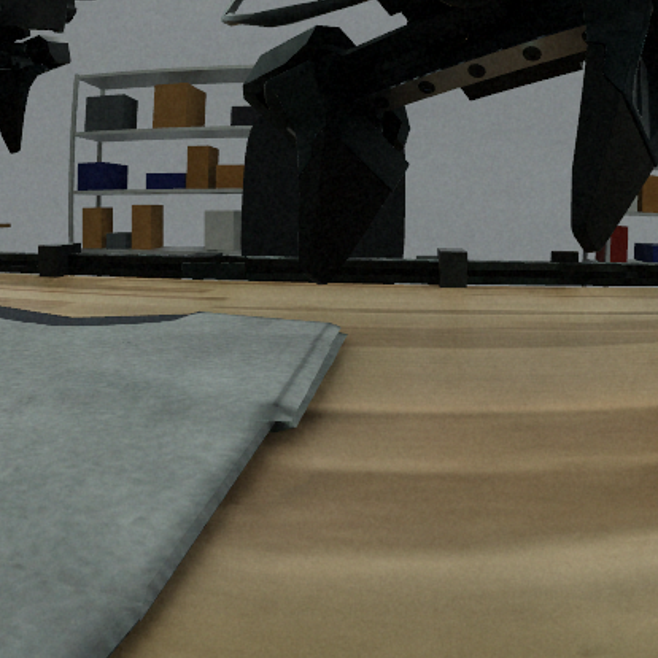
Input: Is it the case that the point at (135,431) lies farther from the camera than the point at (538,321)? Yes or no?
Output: No.
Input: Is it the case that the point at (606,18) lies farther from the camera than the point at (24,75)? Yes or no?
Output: No.
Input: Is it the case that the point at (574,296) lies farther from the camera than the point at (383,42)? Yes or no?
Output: Yes.
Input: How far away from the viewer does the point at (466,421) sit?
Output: 16.9 centimetres.
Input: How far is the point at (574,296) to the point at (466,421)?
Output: 29.0 centimetres.
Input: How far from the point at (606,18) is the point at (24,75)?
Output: 46.5 centimetres.
